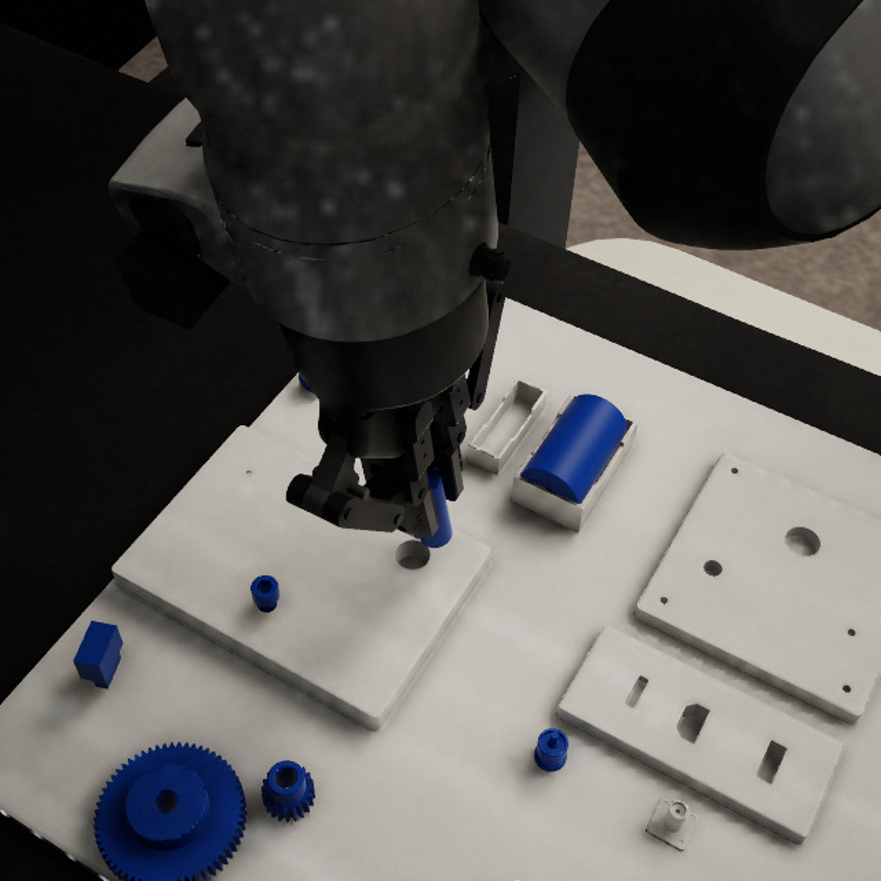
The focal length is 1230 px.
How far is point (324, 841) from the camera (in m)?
0.515
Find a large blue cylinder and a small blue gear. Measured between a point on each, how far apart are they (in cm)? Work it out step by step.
Large blue cylinder: pixel (562, 461), depth ~ 60.2 cm
Small blue gear: pixel (303, 793), depth ~ 51.5 cm
Gap in the image plane ~ 18.1 cm
Depth gap = 60.2 - 51.5 = 8.7 cm
Straight-line distance = sqrt(gap in the image plane**2 + depth gap**2) = sqrt(18.1**2 + 8.7**2) = 20.1 cm
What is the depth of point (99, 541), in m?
0.614
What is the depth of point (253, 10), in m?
0.289
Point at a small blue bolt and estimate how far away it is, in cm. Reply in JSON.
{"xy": [269, 599], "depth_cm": 55.7}
